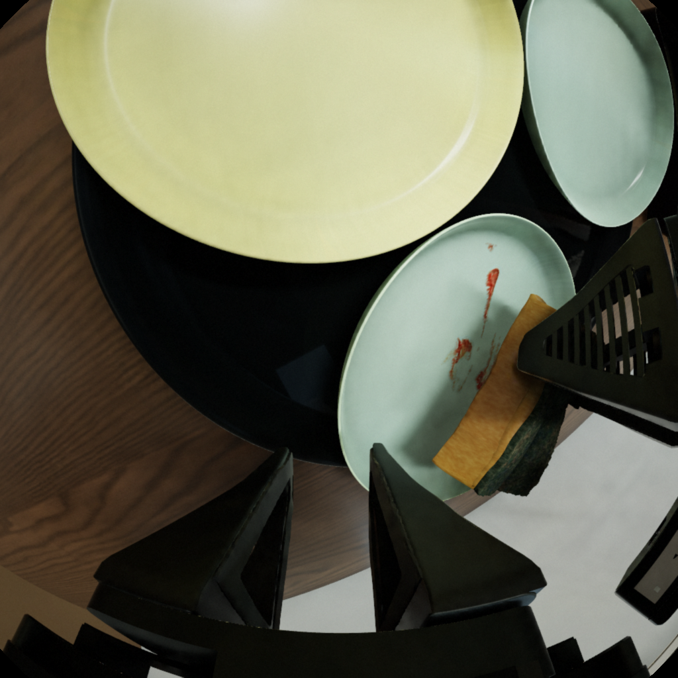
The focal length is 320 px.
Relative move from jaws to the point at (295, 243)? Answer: 12 mm to the left / 73 mm up / 26 mm forward
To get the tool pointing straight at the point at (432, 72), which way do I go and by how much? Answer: 44 mm to the right / 153 mm up
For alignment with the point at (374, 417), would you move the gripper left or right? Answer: right
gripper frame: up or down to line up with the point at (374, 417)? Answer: down
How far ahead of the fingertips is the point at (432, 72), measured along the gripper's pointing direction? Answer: 49 mm
